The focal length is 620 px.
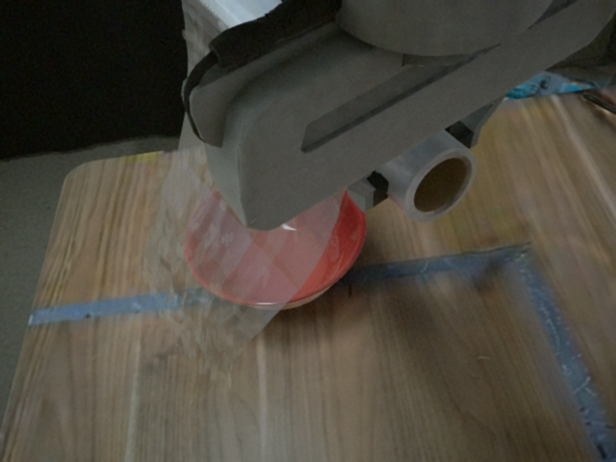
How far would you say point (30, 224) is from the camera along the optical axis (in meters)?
1.93

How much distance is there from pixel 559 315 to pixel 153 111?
68.83 inches

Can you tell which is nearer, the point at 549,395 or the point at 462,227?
the point at 549,395

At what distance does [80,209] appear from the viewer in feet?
2.20

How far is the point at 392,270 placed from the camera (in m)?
0.57

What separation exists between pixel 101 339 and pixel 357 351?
0.753 feet

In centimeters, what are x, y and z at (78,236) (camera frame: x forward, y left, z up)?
(64.5, 23.9, -0.5)

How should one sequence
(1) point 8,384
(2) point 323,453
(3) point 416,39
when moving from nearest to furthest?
1. (3) point 416,39
2. (2) point 323,453
3. (1) point 8,384

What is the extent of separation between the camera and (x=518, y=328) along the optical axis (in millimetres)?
513

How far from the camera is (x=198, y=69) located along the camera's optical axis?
19.7 cm

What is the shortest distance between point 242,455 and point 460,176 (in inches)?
11.02

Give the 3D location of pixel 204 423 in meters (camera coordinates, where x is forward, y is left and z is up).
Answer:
(0.491, 0.082, -0.152)

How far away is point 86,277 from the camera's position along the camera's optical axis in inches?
23.87

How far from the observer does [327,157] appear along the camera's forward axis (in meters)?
0.24

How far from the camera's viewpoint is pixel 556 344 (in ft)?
1.64

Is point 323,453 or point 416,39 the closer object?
point 416,39

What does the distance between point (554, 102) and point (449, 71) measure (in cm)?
50.1
